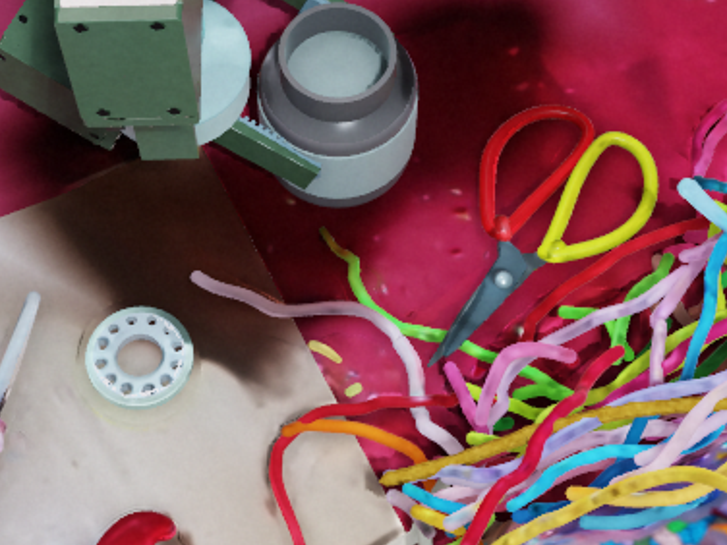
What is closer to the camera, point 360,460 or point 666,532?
point 666,532

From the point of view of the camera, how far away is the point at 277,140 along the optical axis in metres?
0.903

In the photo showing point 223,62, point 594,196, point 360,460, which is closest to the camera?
point 223,62

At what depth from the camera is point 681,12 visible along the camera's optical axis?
3.306ft

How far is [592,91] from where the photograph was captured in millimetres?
986

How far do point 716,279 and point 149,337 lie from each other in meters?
0.277

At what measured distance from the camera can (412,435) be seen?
2.961 ft

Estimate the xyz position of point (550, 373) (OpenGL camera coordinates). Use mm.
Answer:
(92, -50, -917)

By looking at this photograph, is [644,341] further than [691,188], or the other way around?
[644,341]

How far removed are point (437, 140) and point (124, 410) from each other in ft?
0.716

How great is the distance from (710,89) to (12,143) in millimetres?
371

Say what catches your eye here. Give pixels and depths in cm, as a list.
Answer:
- grey jar [335,60]: 92.4 cm
- pale pink strand [397,337]: 91.7 cm
- scissors [507,256]: 93.7 cm

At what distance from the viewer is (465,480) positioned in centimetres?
81.2

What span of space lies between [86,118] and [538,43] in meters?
0.391

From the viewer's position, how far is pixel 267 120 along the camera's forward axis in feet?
2.984

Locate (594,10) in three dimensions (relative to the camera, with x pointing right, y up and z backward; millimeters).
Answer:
(126, 143, -1008)

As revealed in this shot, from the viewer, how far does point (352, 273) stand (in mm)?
928

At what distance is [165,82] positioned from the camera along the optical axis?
64.5cm
